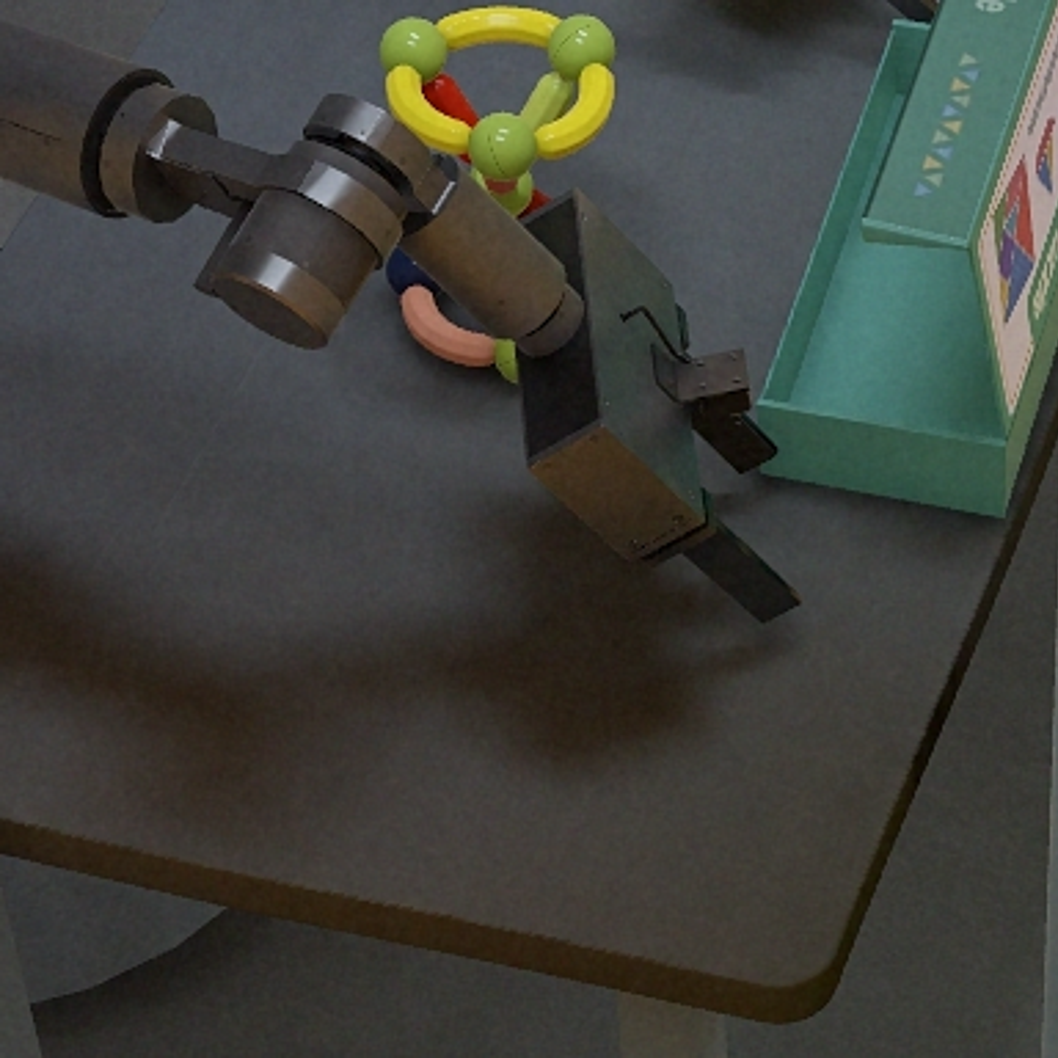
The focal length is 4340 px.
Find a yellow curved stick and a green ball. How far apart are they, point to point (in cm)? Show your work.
Yellow curved stick: at (585, 128), depth ≈ 216.0 cm
Green ball: at (491, 152), depth ≈ 213.4 cm
Gap in the image plane ≈ 4.8 cm
Depth gap = 216.0 - 213.4 = 2.6 cm
Straight-line distance = √(gap in the image plane² + depth gap²) = √(4.8² + 2.6²) = 5.5 cm
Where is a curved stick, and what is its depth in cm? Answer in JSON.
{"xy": [469, 345], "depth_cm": 224.7}
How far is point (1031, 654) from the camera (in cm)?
311.1
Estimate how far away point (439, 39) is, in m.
2.19
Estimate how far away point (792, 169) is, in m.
2.37
